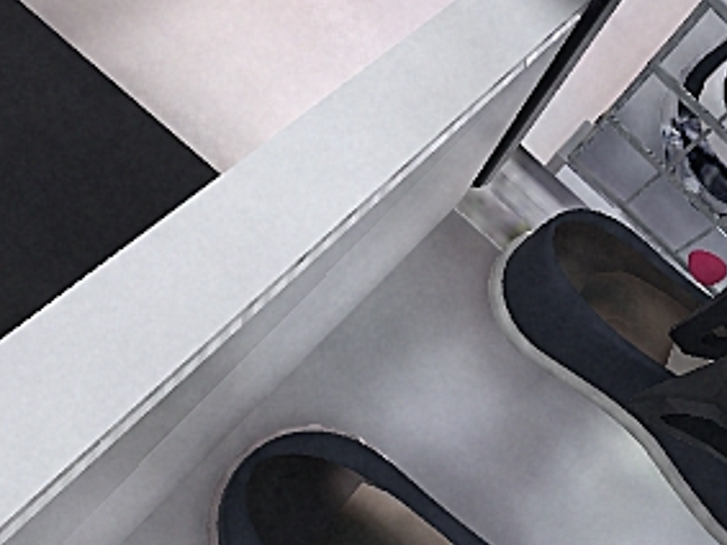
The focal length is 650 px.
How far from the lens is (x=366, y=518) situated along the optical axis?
24.1 centimetres

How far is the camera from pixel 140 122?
0.814m

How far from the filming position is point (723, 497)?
0.263 meters

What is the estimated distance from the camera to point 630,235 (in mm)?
275

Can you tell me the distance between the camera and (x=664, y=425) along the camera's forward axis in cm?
23.0

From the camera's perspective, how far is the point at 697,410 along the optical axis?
0.613 ft

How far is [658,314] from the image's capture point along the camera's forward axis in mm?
280
